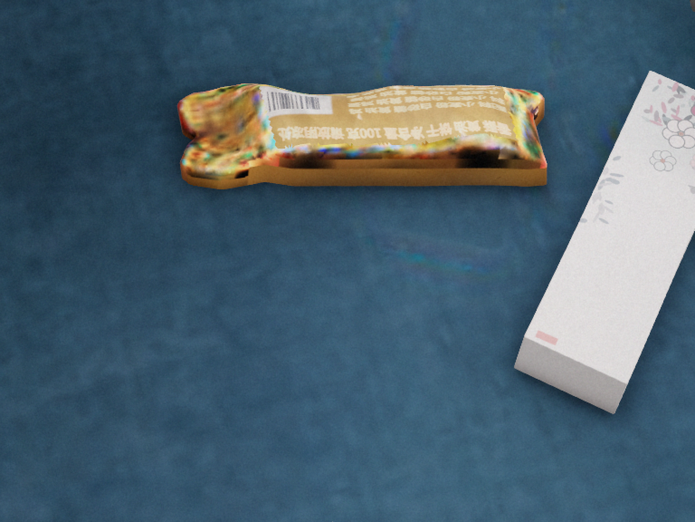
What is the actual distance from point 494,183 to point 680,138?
0.106 meters

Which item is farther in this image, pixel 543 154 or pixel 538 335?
pixel 543 154

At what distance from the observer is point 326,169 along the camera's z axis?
4.275ft

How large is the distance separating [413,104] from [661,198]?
146mm

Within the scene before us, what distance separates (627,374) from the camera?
4.047ft

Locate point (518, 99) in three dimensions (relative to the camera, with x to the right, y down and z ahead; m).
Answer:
(0.096, -0.090, 1.329)

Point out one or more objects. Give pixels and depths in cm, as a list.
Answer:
- golden biscuit packet (434, 122): 130.5 cm
- white box (643, 209): 128.6 cm

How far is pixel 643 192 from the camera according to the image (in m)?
1.291

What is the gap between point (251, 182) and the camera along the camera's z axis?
1311 millimetres

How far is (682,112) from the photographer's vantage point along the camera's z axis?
4.332ft

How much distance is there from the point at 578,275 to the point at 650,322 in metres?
0.045

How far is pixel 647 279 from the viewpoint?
4.146ft

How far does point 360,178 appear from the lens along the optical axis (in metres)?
1.312

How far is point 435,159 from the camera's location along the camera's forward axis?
130.3cm

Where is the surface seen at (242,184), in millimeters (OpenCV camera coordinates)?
(-58, -42, 1310)

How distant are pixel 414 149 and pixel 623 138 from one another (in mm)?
116
